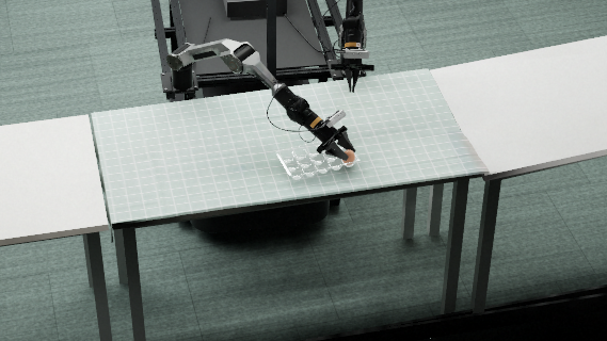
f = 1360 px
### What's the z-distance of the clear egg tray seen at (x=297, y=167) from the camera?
4.38 metres

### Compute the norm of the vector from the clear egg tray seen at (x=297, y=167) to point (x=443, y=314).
0.87 metres

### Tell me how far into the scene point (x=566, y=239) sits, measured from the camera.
5.27 metres

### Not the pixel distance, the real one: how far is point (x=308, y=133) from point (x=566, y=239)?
1.29 metres

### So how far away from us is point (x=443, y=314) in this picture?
4.83 metres

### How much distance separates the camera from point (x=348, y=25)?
4.55 metres

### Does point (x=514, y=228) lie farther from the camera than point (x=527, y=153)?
Yes

